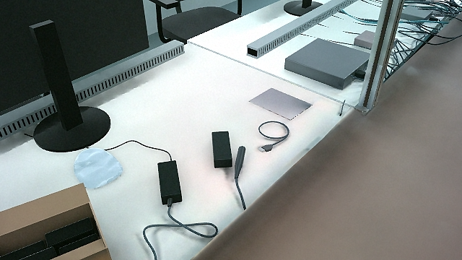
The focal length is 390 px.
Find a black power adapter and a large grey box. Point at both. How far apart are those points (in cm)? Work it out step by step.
Black power adapter: pixel (224, 146), depth ≈ 95.3 cm
Large grey box: pixel (329, 65), depth ≈ 125.8 cm
Gap in the image plane ≈ 41.9 cm
Depth gap = 125.8 − 95.3 = 30.5 cm
Straight-line distance = √(gap in the image plane² + depth gap²) = √(41.9² + 30.5²) = 51.8 cm
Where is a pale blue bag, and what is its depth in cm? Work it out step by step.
Location: (99, 162)
Edge pixels: (77, 179), (113, 155)
Size in the image = √((113 − 77)² + (179 − 155)²) = 43 px
Physical size ≈ 10.1 cm
Depth = focal length × physical size ÷ size in the image = 390 × 10.1 ÷ 43 = 91.6 cm
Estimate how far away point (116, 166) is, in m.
0.927
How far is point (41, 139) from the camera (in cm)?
100.9
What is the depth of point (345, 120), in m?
1.053
